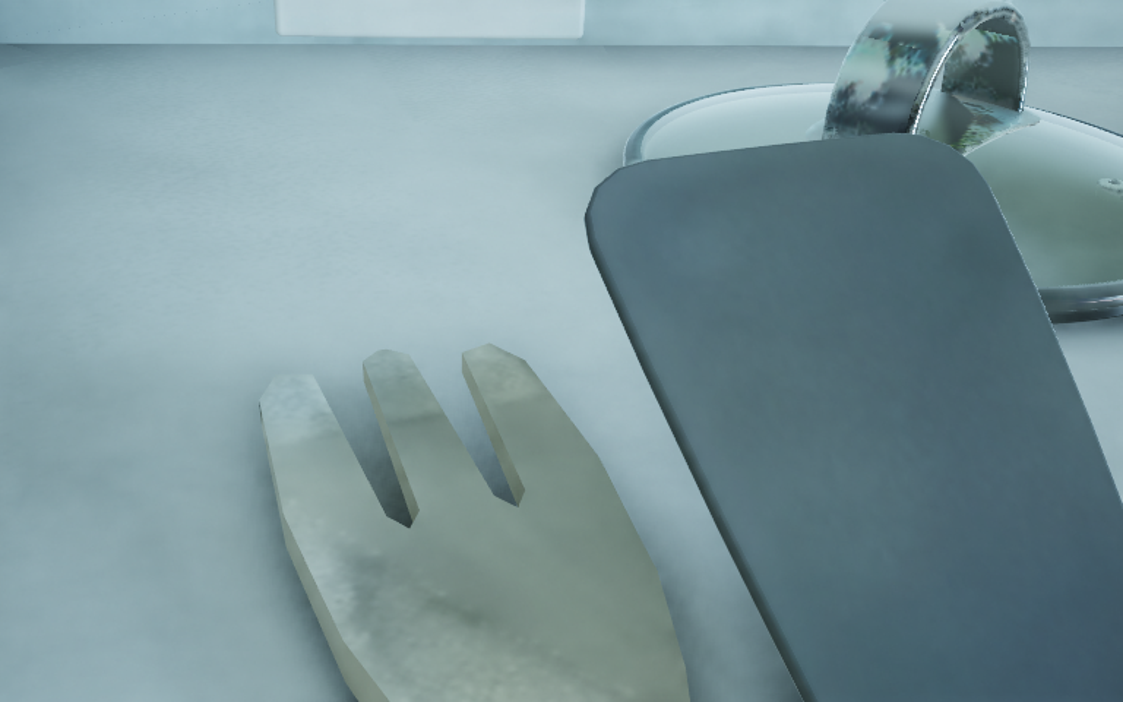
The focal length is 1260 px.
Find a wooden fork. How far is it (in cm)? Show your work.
Pixel: (598, 614)
Opposite edges: (301, 581), (622, 504)
Size in the image = √((622 - 301)² + (581 - 504)²) = 330 px
Real size ≈ 5.4 cm
Distance from the camera = focal length × real size / size in the image = 1260 × 5.4 / 330 = 20.6 cm
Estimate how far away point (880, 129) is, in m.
0.335
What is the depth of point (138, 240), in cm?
32.5
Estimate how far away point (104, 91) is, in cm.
43.3
